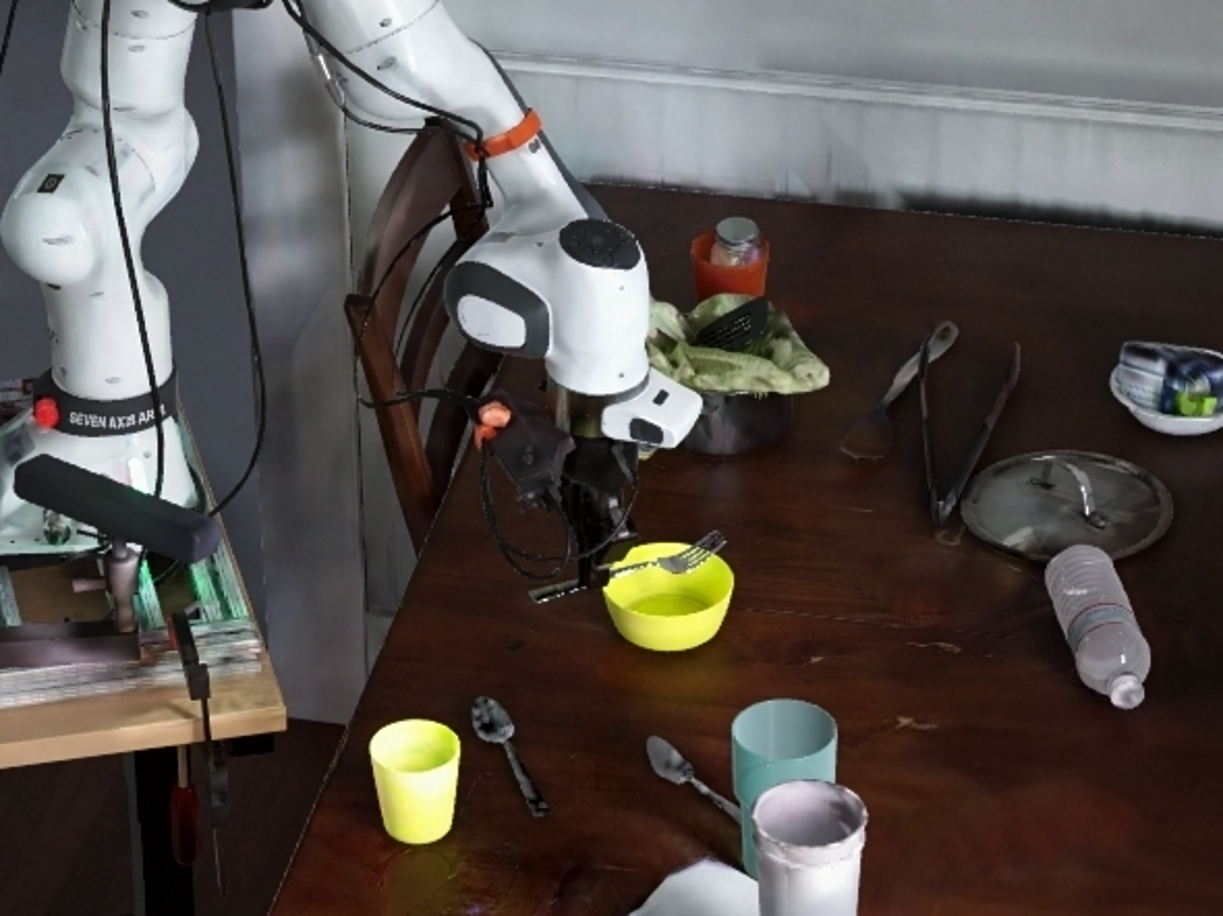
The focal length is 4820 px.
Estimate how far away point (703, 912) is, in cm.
399.3
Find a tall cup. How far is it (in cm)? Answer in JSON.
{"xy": [809, 865], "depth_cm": 374.3}
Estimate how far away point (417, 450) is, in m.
4.589
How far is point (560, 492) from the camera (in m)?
4.269
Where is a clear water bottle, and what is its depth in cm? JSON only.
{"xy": [1083, 616], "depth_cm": 423.4}
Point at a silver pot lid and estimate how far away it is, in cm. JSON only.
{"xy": [1041, 514], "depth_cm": 445.7}
